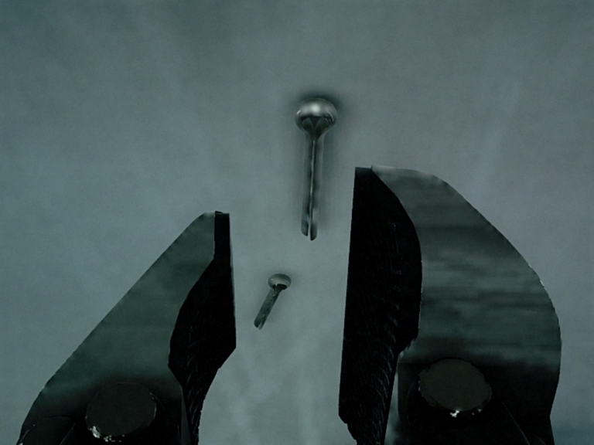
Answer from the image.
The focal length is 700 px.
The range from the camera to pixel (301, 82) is 133 millimetres.
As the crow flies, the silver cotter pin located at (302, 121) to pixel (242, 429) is 291 millimetres.
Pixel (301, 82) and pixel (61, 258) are 103 millimetres apart.
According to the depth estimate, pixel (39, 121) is 144 millimetres from the camera.
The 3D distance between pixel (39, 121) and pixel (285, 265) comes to 85 millimetres.
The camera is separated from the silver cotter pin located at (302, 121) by 137 millimetres.
